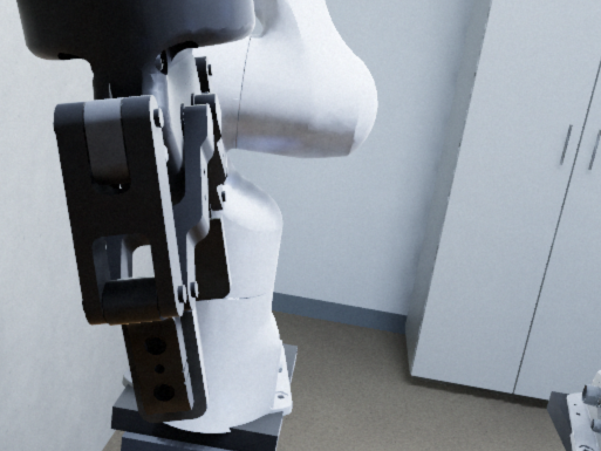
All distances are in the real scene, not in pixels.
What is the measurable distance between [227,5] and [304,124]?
41.2cm

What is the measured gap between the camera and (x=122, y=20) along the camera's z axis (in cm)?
19.4

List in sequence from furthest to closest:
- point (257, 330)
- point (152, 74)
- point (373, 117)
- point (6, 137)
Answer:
1. point (6, 137)
2. point (257, 330)
3. point (373, 117)
4. point (152, 74)

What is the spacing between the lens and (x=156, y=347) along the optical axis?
20.8cm

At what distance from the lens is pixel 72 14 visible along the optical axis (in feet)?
0.64

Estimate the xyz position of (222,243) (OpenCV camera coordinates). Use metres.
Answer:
(-0.034, 0.008, 0.300)

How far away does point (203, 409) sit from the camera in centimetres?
22.0

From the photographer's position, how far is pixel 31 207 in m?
1.36

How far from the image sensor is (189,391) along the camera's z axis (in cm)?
21.3

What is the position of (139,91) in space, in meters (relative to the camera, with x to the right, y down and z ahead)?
(-0.047, -0.039, 0.200)

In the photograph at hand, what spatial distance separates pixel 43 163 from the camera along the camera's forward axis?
137.8cm

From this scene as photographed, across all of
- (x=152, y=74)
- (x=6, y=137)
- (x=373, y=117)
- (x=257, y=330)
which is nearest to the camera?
(x=152, y=74)

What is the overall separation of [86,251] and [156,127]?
3.7 centimetres

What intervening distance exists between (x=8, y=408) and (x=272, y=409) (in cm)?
89.6

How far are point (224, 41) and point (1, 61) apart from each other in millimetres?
1086

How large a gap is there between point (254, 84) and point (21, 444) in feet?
3.97

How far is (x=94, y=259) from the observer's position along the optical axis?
18.0 cm

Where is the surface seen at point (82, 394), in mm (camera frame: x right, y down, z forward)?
(-570, 441, 1817)

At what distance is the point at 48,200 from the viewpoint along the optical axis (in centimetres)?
142.7

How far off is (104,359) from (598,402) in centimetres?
148.0

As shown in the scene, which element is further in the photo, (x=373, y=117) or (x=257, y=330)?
(x=257, y=330)
